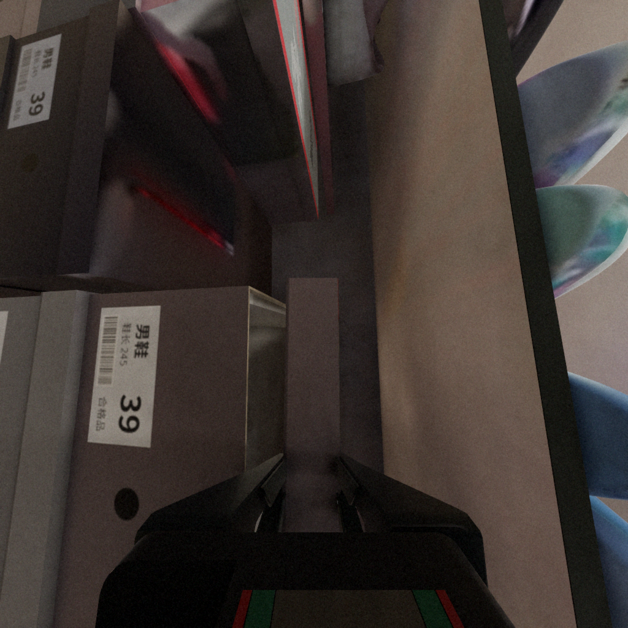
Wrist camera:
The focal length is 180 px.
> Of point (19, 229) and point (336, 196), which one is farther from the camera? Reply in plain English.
Depth comparison of point (336, 196) and point (19, 229): the farther is point (336, 196).
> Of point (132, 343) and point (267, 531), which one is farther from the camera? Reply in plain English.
Depth comparison of point (267, 531) and point (132, 343): the farther is point (132, 343).
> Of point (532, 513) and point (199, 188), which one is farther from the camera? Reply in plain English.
Depth comparison of point (199, 188) and point (532, 513): the farther is point (199, 188).
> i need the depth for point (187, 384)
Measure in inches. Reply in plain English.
From where the picture was taken, point (187, 384) is about 4.2 inches away.
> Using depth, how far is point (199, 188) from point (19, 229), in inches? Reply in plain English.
A straight line from point (199, 188) to point (19, 229) would be 5.9 inches long.
